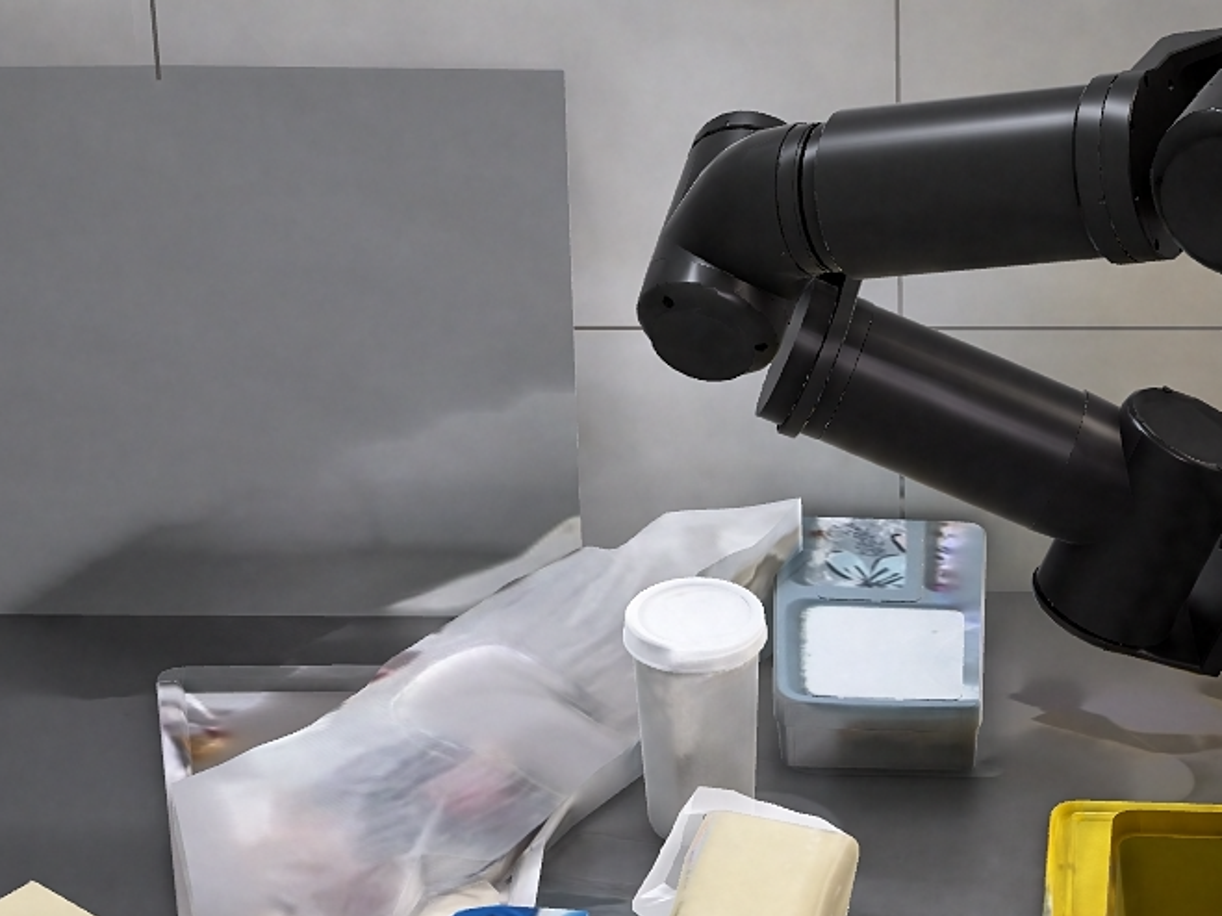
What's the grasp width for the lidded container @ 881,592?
Around 0.12m.

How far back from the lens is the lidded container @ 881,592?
Around 3.32m.

